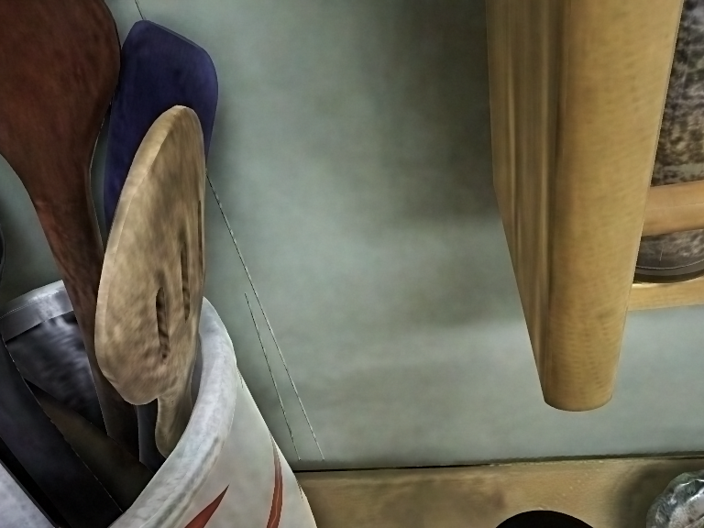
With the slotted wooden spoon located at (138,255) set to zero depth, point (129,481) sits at fifteen centimetres.
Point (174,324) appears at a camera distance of fifteen centimetres.
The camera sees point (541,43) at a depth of ten centimetres.
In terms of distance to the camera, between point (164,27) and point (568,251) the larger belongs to point (164,27).
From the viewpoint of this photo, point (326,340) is twenty-nine centimetres away.
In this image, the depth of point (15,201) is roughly twenty-four centimetres.
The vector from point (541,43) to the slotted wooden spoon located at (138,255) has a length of eight centimetres.
